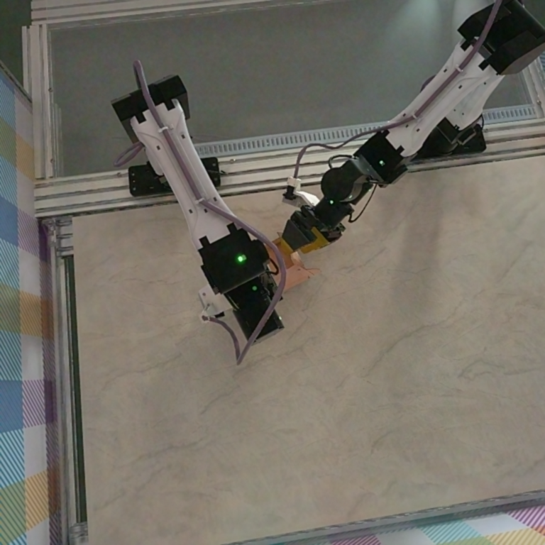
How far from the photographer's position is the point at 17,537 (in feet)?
2.51

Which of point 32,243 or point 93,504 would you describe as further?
point 32,243

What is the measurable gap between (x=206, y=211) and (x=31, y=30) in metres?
0.92

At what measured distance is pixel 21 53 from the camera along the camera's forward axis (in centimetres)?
196.6

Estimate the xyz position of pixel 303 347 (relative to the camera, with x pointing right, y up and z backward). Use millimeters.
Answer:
(65, -157, -951)

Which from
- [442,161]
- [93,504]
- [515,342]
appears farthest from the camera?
[442,161]

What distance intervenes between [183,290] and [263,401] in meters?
0.29

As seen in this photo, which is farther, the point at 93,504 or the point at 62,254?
the point at 62,254

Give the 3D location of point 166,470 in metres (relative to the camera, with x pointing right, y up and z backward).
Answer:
(-0.208, -0.390, -0.889)

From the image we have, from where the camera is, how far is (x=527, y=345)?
0.96m

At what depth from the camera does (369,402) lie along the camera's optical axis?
92.9 cm

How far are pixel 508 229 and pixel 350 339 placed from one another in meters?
0.44

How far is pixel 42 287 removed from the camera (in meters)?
0.99

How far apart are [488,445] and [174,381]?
0.65m

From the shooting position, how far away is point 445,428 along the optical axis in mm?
921

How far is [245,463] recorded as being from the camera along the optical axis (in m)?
0.90

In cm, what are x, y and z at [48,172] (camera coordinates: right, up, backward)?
(-50.9, 22.8, -102.9)

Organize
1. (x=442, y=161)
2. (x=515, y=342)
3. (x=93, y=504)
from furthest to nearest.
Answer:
(x=442, y=161) > (x=515, y=342) > (x=93, y=504)

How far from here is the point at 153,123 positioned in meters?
0.55

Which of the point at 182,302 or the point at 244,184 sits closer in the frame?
the point at 182,302

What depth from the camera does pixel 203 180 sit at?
0.56m

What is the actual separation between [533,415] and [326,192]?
642mm

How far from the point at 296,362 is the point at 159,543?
1.409 ft
